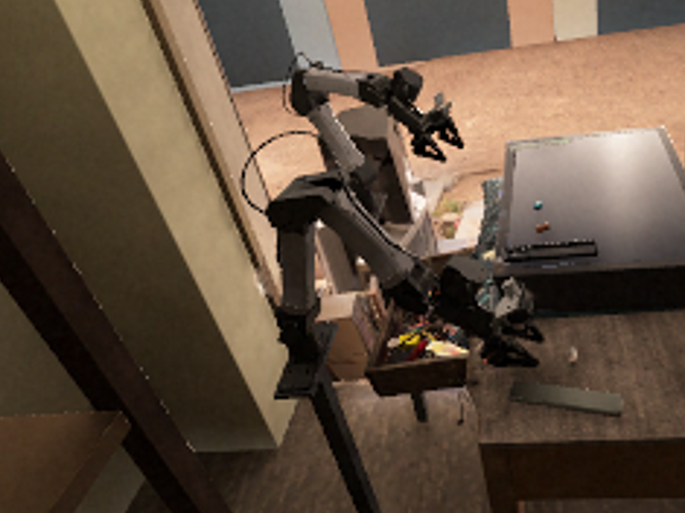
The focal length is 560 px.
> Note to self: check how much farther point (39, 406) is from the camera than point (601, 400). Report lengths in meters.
Approximately 1.08 m.
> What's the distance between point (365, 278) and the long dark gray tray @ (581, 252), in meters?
It's about 1.75 m.
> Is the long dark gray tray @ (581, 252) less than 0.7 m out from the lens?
no
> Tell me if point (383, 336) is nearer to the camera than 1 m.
no
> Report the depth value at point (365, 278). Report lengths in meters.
About 2.83 m from the camera.
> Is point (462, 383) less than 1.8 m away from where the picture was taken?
yes
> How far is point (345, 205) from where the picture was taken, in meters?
0.94 m or so.
